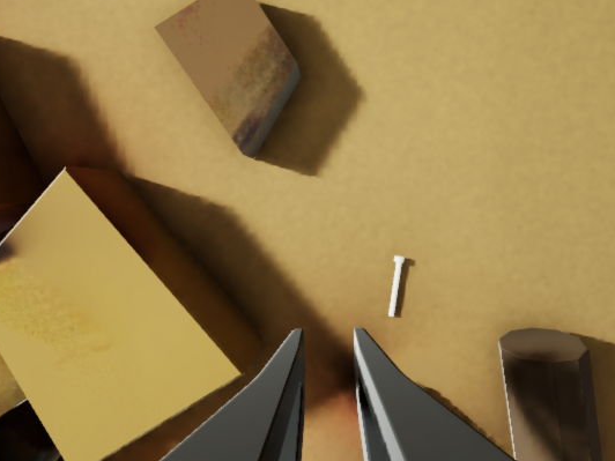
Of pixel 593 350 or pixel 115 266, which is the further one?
pixel 593 350

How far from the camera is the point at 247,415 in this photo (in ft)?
0.207

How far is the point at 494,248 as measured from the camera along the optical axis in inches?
6.78

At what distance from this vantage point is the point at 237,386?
19.1cm

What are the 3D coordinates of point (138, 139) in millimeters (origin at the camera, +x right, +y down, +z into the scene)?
(-87, -47, 181)

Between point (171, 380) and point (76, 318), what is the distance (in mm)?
48

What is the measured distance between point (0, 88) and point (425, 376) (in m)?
0.267

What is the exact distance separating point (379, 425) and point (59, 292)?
5.75 inches

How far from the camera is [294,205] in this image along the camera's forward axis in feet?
0.584

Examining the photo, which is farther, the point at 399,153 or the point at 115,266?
the point at 399,153

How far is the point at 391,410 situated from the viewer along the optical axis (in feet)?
0.204

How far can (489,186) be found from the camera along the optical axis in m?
0.169

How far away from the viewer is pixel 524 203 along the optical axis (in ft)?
0.553

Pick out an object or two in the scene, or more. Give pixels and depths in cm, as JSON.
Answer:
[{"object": "offcut", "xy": [259, 75], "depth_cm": 15.2}, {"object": "wooden block", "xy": [143, 306], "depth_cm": 15.0}]

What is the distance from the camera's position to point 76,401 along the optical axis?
157 mm

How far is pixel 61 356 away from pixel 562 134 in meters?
0.251

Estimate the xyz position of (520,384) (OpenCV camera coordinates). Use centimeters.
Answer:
(9.5, 6.8, 15.2)

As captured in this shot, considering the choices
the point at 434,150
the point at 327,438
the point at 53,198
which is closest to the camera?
the point at 53,198
